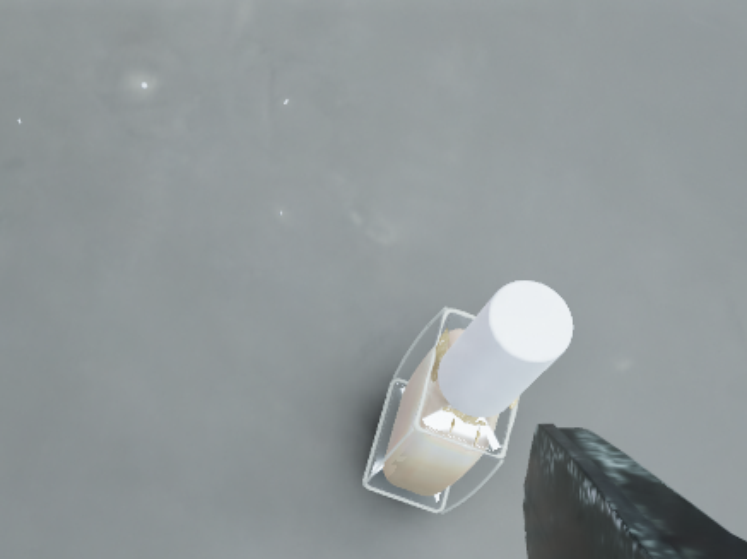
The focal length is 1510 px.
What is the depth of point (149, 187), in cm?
32.4
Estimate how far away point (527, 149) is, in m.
0.34
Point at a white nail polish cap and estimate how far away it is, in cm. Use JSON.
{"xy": [505, 354], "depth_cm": 25.1}
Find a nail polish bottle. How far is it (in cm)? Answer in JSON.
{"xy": [417, 448], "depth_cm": 28.0}
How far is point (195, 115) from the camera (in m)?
0.33
